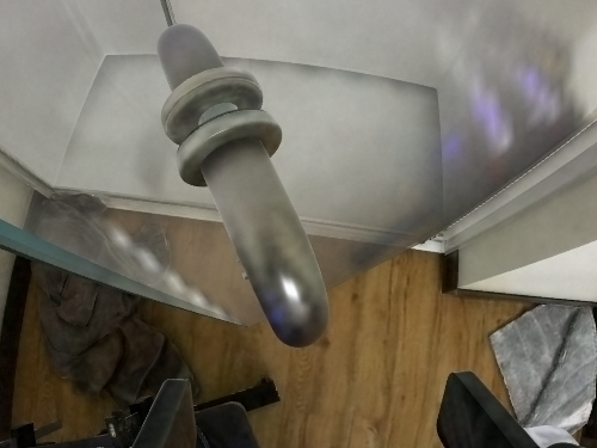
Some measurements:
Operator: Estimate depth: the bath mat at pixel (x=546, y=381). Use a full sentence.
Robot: Along the camera's viewing axis, the bath mat at pixel (x=546, y=381) is 45.7 inches out.
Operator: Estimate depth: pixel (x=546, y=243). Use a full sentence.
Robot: Along the camera's viewing axis, pixel (x=546, y=243) is 28.1 inches out.
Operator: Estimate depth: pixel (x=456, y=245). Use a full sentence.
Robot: Along the camera's viewing axis, pixel (x=456, y=245) is 47.1 inches out.
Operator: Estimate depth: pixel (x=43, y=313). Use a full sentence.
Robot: Along the camera's viewing axis, pixel (x=43, y=313) is 43.2 inches out.
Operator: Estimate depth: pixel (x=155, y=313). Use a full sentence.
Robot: Along the camera's viewing axis, pixel (x=155, y=313) is 45.9 inches out.
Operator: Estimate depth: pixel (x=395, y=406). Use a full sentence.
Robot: Along the camera's viewing axis, pixel (x=395, y=406) is 44.4 inches out.
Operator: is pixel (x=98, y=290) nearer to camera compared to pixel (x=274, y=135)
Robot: No.
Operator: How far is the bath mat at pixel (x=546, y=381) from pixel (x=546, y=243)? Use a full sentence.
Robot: The Euclidean distance from the bath mat at pixel (x=546, y=381) to pixel (x=546, y=243) measures 33.0 inches.
